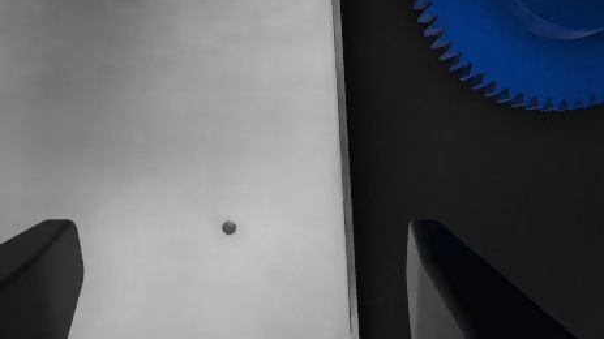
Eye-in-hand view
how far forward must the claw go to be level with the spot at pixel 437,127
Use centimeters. 5.8 centimeters
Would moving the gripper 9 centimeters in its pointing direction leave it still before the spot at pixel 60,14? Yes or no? No
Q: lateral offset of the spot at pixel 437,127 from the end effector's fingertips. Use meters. 0.036 meters to the right
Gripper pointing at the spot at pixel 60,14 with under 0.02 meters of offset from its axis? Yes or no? No
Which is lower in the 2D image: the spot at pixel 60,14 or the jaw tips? The jaw tips
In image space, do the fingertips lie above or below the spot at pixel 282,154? Below
